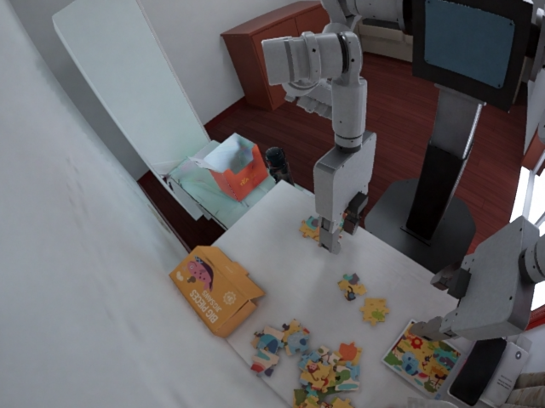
Q: Say the depth of the open orange carton at x=249, y=167. Measure in centimeters. No need to be exact. Use a full sentence.
A: The camera sees the open orange carton at x=249, y=167 at a depth of 113 cm.
Q: Report the depth value at the orange puzzle box at x=206, y=292. Measure in centimeters. No need to be exact. Use a full sentence.
A: Looking through the camera, the orange puzzle box at x=206, y=292 is about 60 cm away.
Q: camera to pixel x=443, y=393 distance pls
Measure in centimeters. No need to be exact. Use a full sentence.
A: Seen from the camera, pixel x=443, y=393 lies at a depth of 37 cm.
Q: checking depth order, pixel x=303, y=388 or pixel x=294, y=305 nearer the camera? Use a full sentence.
A: Between pixel x=303, y=388 and pixel x=294, y=305, the one more in the foreground is pixel x=303, y=388.
Q: Is the phone at x=475, y=382 less than 18 cm out from the lens?
A: no
